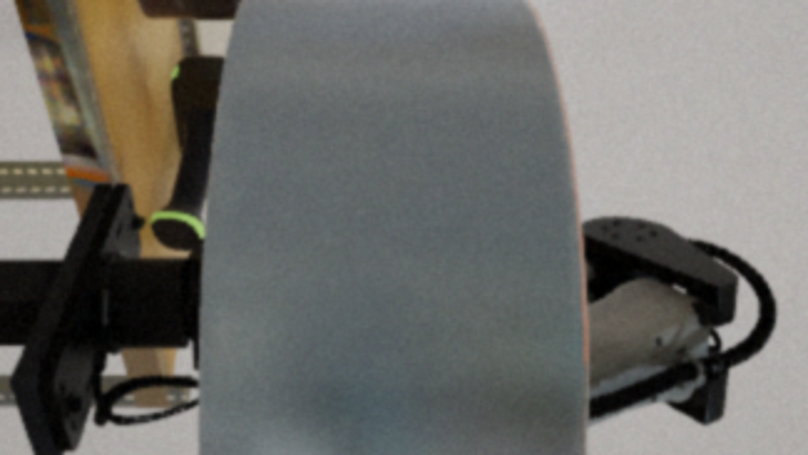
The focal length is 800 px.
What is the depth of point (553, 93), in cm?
11.9
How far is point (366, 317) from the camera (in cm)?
10.6
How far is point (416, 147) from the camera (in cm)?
11.4
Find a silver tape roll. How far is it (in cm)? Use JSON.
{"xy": [386, 317], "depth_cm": 10.6}
